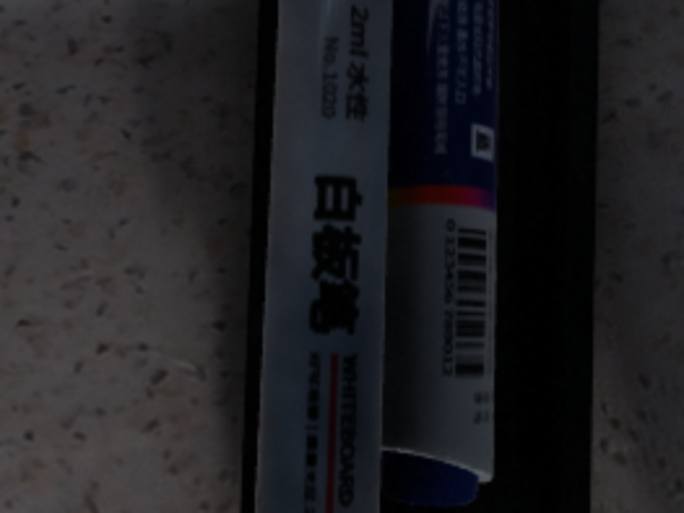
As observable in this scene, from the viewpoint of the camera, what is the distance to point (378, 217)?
8.6cm

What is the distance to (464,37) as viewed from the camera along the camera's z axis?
100mm

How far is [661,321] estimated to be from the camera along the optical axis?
5.35 inches

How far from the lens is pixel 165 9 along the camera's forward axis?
13.7 centimetres

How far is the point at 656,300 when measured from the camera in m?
0.136

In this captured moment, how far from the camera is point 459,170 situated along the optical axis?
98 mm

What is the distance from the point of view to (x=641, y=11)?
0.464 ft

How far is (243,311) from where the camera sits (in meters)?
0.133

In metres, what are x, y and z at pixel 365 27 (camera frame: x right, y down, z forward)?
(0.003, -0.029, 0.086)

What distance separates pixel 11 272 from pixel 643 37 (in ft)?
0.450

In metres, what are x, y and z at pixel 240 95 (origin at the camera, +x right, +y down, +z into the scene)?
(-0.021, -0.032, 0.137)

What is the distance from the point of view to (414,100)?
10.0cm

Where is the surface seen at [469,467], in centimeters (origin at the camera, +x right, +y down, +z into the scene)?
(1.8, 3.0, 9.5)
